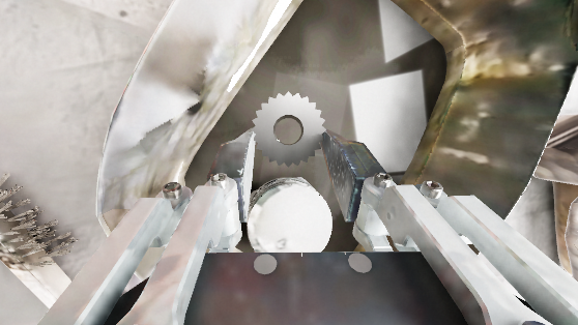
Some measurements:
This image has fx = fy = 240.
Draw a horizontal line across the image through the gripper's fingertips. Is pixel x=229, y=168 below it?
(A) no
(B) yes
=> (B) yes
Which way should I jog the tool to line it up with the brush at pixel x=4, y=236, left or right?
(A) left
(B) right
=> (A) left
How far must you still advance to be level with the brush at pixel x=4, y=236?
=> 11 mm
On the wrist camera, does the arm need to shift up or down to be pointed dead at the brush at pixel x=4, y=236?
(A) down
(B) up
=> (A) down
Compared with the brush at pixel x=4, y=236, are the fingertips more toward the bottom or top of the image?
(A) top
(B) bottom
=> (A) top
